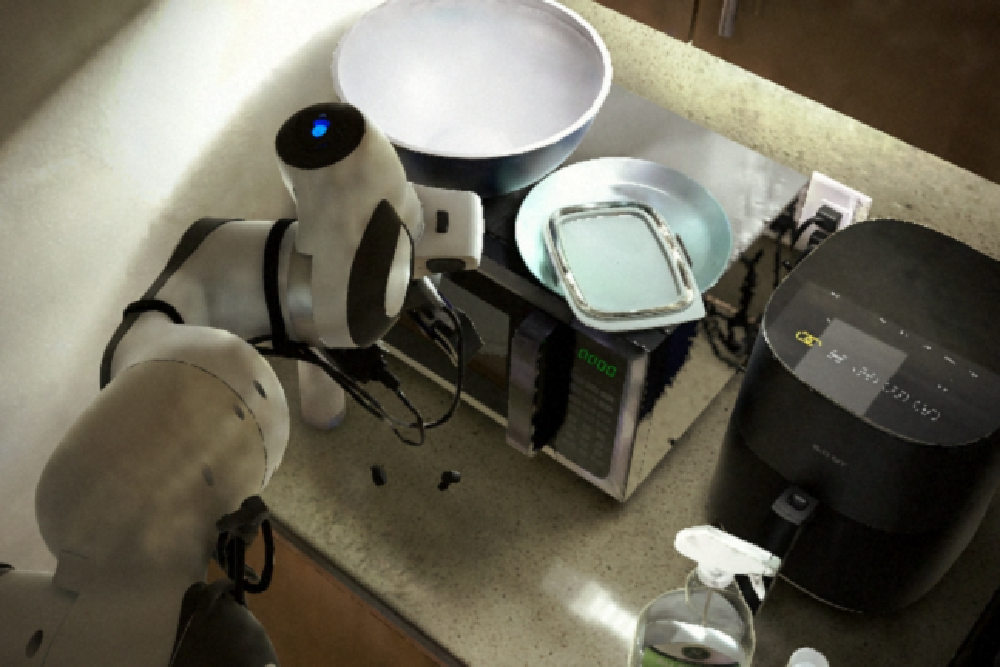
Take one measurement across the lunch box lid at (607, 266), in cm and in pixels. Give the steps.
Physical size ≈ 14.6 cm
Endpoints: (551, 276), (688, 253)
Apparent size = √((688 - 551)² + (276 - 253)²) = 139 px
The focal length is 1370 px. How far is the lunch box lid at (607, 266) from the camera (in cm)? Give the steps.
Depth = focal length · physical size / apparent size = 1370 · 14.6 / 139 = 143.9 cm
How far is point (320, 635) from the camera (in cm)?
176.1
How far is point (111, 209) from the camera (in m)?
1.402
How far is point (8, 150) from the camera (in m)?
1.252
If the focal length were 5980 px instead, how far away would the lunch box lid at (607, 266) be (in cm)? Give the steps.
Depth = focal length · physical size / apparent size = 5980 · 14.6 / 139 = 628.1 cm
